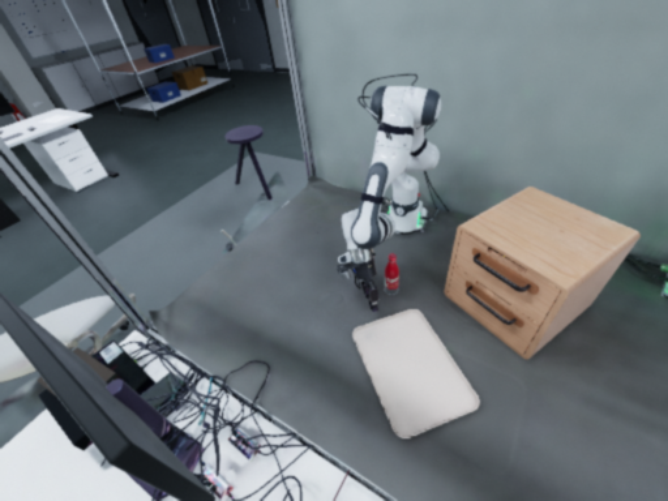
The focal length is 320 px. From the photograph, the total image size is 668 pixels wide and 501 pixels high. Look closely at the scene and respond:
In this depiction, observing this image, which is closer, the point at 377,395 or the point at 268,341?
the point at 377,395

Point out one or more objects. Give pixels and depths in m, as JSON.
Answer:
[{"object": "wooden drawer cabinet", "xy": [583, 257], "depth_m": 0.848}, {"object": "tray", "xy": [416, 399], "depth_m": 0.941}, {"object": "red bottle", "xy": [393, 283], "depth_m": 1.198}]

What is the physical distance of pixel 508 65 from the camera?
1.121 metres

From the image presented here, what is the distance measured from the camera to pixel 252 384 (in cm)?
103.4

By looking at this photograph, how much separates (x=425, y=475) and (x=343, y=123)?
1.465 m

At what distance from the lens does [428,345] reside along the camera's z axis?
3.503 feet

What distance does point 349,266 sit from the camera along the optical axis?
1.095m

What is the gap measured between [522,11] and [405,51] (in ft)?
1.321

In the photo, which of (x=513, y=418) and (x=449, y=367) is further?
(x=449, y=367)

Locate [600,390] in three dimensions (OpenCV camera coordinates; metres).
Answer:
(0.760, 0.400, 0.914)

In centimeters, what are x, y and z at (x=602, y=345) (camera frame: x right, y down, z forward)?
(84.7, 29.9, 101.4)

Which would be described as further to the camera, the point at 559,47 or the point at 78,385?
the point at 559,47

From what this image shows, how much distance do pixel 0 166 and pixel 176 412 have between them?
80.8cm

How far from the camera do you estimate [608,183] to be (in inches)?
46.30

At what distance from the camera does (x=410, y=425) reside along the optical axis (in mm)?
891

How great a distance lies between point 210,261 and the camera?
262.7 cm

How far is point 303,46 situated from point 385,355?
139.6 centimetres

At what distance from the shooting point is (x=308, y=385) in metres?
1.009
